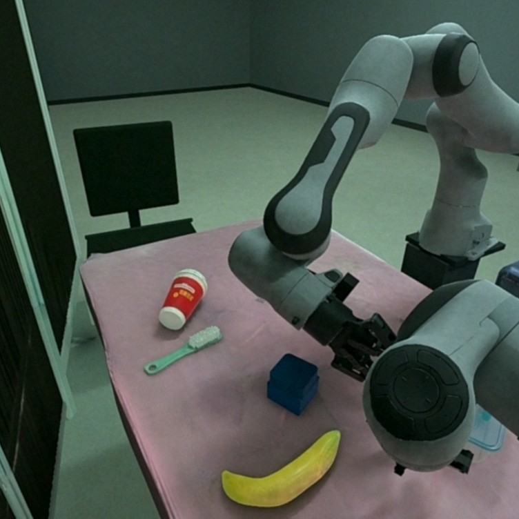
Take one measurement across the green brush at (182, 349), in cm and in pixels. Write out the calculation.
Actual size: about 16.3 cm
Opposite edges: (144, 369), (219, 330)
Size in the image = sqrt((219 - 144)^2 + (369 - 330)^2) = 85 px
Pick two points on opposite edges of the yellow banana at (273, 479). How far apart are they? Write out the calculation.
Actual size: about 15.9 cm
Opposite edges: (229, 496), (334, 457)
Size in the image = sqrt((334 - 229)^2 + (496 - 457)^2) = 112 px
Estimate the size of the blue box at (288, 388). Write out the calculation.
Actual size: about 8.6 cm
Opposite edges: (279, 404), (306, 361)
Size in the image = sqrt((306 - 279)^2 + (404 - 361)^2) = 51 px
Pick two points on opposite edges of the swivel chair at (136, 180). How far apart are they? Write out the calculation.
Actual size: about 39.5 cm
Opposite edges: (85, 192), (176, 172)
Size in the image = sqrt((176 - 85)^2 + (192 - 172)^2) = 93 px
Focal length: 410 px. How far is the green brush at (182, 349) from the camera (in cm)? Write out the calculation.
Distance from the camera = focal length * actual size / size in the image = 410 * 16.3 / 85 = 78.6 cm
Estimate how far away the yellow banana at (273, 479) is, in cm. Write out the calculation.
Distance from the camera = focal length * actual size / size in the image = 410 * 15.9 / 112 = 58.2 cm
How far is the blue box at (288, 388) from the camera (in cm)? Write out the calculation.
Distance from the camera = focal length * actual size / size in the image = 410 * 8.6 / 51 = 69.1 cm
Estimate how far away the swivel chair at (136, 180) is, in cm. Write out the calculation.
Distance from the camera = focal length * actual size / size in the image = 410 * 39.5 / 93 = 174.1 cm
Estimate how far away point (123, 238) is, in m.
1.823
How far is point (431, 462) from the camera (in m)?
0.329
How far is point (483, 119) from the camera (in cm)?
89.9
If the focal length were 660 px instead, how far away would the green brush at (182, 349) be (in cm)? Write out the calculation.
Distance from the camera = focal length * actual size / size in the image = 660 * 16.3 / 85 = 126.6 cm
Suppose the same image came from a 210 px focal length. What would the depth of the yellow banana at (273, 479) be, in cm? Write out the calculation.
Distance from the camera = focal length * actual size / size in the image = 210 * 15.9 / 112 = 29.8 cm
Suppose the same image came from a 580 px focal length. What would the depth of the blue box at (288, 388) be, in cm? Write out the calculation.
Distance from the camera = focal length * actual size / size in the image = 580 * 8.6 / 51 = 97.8 cm
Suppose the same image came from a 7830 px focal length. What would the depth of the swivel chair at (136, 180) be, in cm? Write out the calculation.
Distance from the camera = focal length * actual size / size in the image = 7830 * 39.5 / 93 = 3325.6 cm
